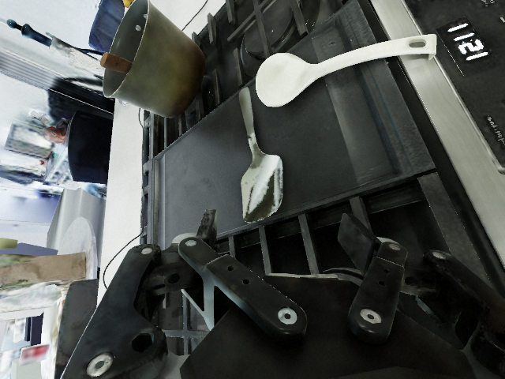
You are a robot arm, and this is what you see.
Lining my fingers up with the wooden utensil at (114,65) takes a sideways move of 21.1 cm left.
Centering the claw on the large pot at (151,75) means moving it 17.6 cm left and 12.4 cm up.
Between the silver utensil at (263,204) and the white ladle at (283,78), the end-of-arm tool is nearest to the silver utensil.
The side-to-side move that centers the gripper on the spot at pixel (222,144) is 5.5 cm left.
To point right at the spot at pixel (361,170), I need to shift 9.9 cm right and 1.4 cm up.
